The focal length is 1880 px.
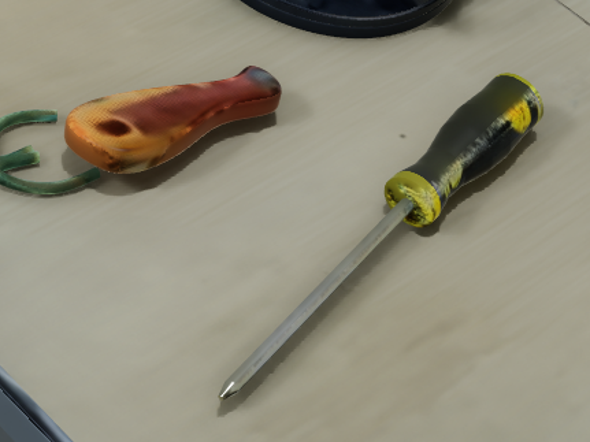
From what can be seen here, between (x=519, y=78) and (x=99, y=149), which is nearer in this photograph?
(x=99, y=149)

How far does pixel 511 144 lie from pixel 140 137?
0.599ft

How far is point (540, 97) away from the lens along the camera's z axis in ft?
3.06

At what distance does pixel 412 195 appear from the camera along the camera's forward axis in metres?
0.88

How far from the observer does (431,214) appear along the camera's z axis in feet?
2.88

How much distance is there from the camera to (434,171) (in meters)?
0.88

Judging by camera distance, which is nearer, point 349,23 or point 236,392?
point 236,392

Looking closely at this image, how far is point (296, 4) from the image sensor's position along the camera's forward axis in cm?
97.4

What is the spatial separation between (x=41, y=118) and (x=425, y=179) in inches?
7.32

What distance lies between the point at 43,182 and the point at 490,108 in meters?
0.22

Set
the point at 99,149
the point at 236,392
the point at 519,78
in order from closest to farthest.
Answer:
1. the point at 236,392
2. the point at 99,149
3. the point at 519,78

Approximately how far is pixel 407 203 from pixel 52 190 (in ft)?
0.54

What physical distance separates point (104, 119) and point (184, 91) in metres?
0.05

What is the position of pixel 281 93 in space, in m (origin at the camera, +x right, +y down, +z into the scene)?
(-0.007, -0.062, 0.917)

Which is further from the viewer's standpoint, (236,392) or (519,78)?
(519,78)

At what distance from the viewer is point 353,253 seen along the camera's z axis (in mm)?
851

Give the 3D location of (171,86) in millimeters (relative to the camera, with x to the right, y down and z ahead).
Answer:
(-59, -64, 900)

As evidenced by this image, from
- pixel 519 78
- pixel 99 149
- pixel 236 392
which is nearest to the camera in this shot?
pixel 236 392

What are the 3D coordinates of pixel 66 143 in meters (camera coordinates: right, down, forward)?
(-0.106, -0.036, 0.875)

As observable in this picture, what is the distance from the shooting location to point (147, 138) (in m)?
0.87

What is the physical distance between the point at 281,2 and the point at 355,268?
0.19 metres

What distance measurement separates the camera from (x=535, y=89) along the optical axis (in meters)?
0.93

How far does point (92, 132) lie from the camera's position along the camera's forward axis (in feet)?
2.84
